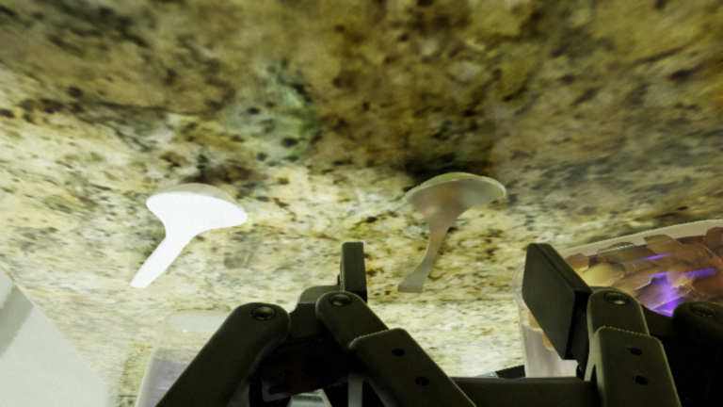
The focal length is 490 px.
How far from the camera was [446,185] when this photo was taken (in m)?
0.18

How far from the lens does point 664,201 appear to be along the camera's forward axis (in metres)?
0.20

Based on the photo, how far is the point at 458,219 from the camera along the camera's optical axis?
0.22 meters

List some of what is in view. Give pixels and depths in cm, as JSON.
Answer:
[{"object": "white spoon", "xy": [177, 216], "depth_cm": 20.3}, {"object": "metal spoon", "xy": [437, 197], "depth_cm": 19.1}]

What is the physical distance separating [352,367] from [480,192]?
0.322 ft

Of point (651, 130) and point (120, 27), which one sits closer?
point (120, 27)

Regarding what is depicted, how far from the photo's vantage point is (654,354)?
0.09 meters

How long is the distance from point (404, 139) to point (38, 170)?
0.14 meters

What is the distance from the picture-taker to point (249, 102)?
144 mm

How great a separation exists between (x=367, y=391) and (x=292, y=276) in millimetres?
195

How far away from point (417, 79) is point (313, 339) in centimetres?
7.4

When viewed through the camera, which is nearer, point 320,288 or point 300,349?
point 300,349

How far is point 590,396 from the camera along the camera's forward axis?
3.66 inches

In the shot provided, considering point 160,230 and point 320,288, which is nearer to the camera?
point 320,288

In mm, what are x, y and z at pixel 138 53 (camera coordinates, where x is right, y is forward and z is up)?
(-58, 127, 39)

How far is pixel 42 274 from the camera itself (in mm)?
290

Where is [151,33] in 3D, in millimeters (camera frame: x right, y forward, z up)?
(-52, 121, 42)

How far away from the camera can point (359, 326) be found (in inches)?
4.34
